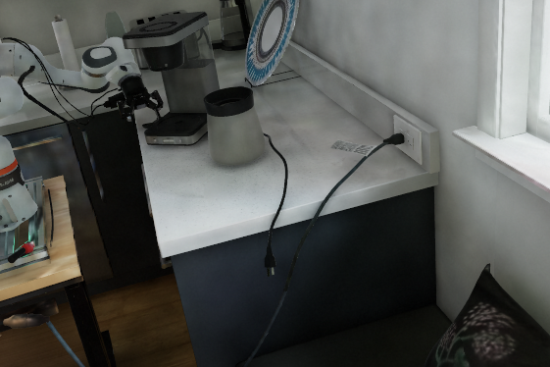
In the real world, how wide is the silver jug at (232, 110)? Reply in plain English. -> From the image, the width of the silver jug at (232, 110) is estimated at 14 centimeters.
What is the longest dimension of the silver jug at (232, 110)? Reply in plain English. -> Judging from the image, the silver jug at (232, 110) is about 22 centimeters long.
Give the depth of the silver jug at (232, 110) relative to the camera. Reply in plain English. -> The camera is separated from the silver jug at (232, 110) by 142 centimeters.
